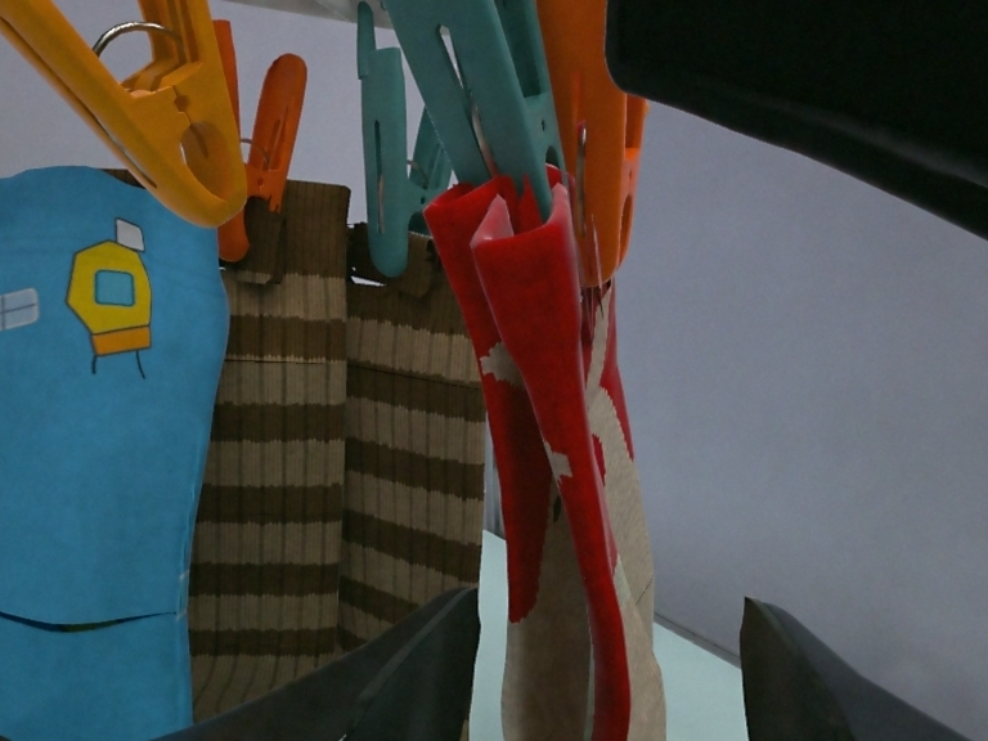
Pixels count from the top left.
Q: Quick one: fingertip distance to the spot at (557, 209)? Give it in centimeters. Roughly is fine.
A: Something like 6 cm.
Q: Where is the spot at (259, 494) left-right relative to the gripper fingers, and how far? Give it in centimeters. Roughly is fine.
A: Probably 11 cm to the left.
Q: how far do I still have to push forward to be even with the spot at (259, 494)
Give it in centimeters. Roughly is fine.
A: Close to 8 cm.
